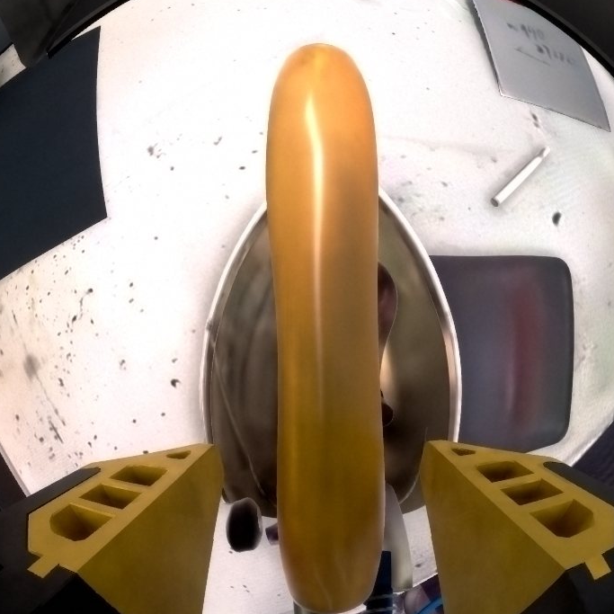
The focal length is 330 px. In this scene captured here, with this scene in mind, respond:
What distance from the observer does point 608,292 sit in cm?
19.7

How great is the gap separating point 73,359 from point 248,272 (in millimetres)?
139

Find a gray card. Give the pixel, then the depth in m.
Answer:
(517,44), 0.190 m

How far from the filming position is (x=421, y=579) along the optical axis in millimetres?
185

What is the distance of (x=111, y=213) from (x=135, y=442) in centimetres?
14.8

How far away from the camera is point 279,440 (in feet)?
0.25

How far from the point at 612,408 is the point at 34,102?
0.58 m

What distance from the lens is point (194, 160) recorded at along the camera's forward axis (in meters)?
0.19

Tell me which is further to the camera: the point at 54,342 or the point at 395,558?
the point at 54,342

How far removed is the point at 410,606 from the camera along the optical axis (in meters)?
0.53

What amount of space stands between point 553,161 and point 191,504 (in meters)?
0.31

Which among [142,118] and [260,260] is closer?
[260,260]

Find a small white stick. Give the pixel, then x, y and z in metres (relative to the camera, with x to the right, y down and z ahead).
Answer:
(518, 176), at (0.147, -0.094, 0.188)

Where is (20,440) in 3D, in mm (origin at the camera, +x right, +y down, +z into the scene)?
(-227, 101, 176)

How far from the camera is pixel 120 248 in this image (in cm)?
18.4

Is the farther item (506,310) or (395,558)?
(506,310)

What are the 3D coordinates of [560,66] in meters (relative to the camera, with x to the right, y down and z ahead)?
(0.241, -0.239, 0.193)

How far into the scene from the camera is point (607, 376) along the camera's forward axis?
19.6cm

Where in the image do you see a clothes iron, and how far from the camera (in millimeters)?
[345, 323], 71 millimeters

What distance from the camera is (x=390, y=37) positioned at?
19.5cm
